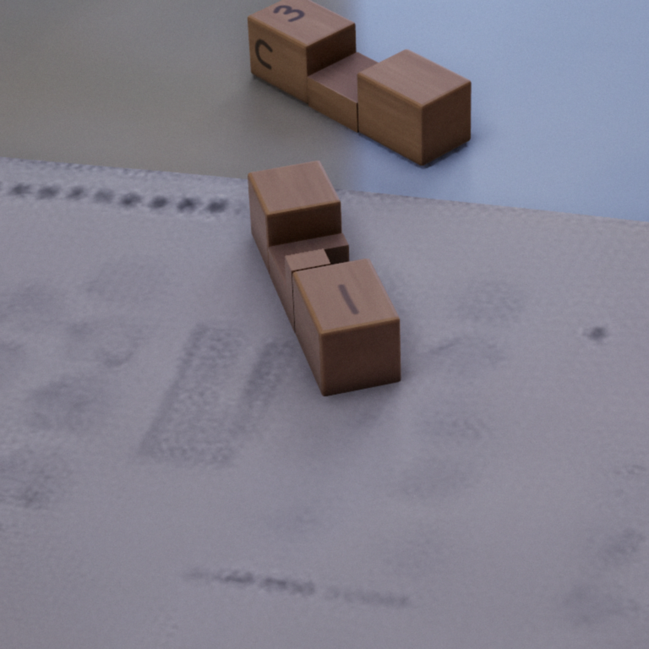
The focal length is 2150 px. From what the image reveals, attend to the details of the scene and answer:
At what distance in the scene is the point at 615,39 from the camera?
59.7 centimetres

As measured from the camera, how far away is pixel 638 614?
415 millimetres

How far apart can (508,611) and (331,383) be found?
0.250ft

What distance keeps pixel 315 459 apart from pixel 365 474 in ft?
0.039

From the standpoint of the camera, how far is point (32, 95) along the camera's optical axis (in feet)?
1.914

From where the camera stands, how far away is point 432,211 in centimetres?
52.8

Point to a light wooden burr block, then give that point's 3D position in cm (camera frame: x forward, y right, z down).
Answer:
(309, 41), at (56.4, -0.4, -7.4)

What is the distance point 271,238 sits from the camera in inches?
19.78

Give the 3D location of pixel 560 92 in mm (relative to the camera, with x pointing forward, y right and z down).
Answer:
(575, 63, -62)

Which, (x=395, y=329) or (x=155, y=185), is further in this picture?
(x=155, y=185)

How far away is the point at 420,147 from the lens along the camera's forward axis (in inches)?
21.40

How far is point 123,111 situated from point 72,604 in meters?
0.189

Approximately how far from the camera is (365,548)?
1.419ft

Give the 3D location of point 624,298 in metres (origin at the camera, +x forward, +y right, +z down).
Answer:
(0.496, 0.069, -0.006)

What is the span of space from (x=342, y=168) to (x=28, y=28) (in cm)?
11.9

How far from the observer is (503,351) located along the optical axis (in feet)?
1.583

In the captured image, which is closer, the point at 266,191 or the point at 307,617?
the point at 307,617

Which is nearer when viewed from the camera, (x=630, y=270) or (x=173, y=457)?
(x=173, y=457)
